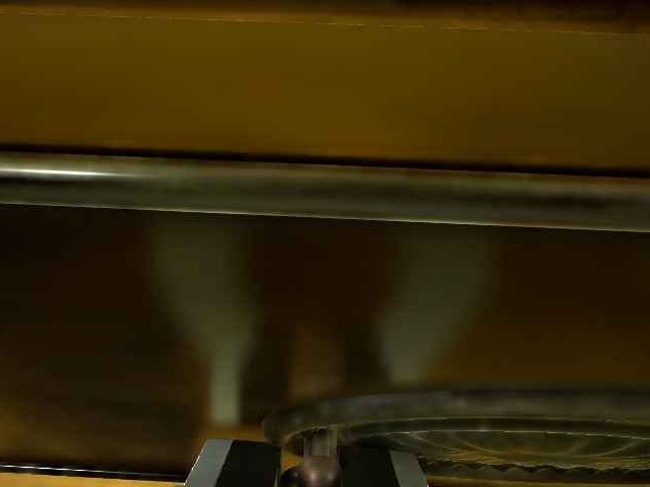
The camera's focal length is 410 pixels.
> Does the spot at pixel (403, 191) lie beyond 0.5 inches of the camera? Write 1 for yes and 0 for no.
1
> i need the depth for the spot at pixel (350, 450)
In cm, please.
7.8 centimeters
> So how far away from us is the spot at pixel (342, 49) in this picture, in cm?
3.6 centimeters
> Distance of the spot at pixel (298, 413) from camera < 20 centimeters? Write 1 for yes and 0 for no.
1
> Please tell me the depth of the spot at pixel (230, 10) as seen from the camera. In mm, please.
298 millimeters
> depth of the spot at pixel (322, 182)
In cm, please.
2.6 centimeters
